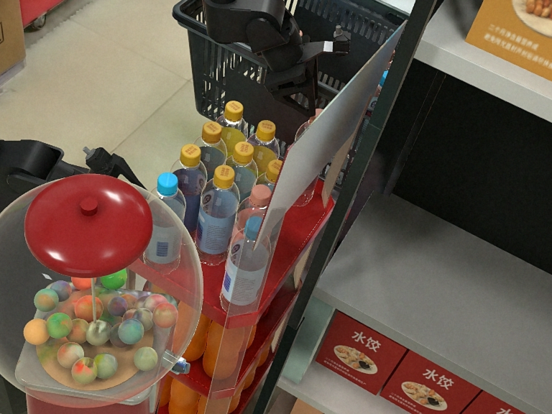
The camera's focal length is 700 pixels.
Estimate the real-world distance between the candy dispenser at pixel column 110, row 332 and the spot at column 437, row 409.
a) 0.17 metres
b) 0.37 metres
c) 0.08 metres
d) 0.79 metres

d

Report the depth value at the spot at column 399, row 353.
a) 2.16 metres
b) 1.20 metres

b

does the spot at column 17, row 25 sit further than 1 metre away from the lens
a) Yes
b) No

a

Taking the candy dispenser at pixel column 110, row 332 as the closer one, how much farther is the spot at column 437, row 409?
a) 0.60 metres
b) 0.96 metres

a

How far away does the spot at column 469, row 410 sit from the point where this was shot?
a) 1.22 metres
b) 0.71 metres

a

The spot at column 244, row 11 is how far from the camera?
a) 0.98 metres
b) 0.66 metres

a

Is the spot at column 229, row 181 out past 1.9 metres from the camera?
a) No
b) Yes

a

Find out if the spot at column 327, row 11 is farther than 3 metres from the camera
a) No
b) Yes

a

